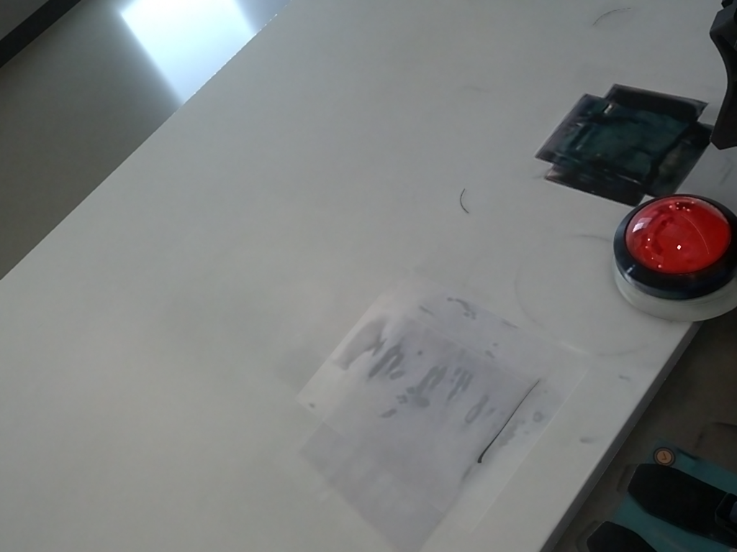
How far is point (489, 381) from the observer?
1.955ft

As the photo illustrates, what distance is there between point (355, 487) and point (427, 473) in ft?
0.22

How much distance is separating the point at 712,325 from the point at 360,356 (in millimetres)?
946

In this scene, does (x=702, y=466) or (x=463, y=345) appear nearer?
(x=463, y=345)

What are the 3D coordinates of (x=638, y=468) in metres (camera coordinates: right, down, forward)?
(0.466, 0.334, 1.152)

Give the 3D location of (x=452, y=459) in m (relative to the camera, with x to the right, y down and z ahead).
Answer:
(0.071, 0.156, 0.567)

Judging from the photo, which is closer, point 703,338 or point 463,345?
point 463,345

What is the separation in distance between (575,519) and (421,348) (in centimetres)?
74.6

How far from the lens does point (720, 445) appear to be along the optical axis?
1.18m

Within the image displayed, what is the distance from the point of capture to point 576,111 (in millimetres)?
747

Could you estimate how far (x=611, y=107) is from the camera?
731 millimetres

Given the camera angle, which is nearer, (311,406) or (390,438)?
(390,438)

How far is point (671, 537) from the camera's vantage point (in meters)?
1.09

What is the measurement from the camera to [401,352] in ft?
2.13

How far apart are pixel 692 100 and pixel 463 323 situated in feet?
1.12

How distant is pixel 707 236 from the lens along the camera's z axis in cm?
53.5

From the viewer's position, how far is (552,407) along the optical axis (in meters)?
0.56
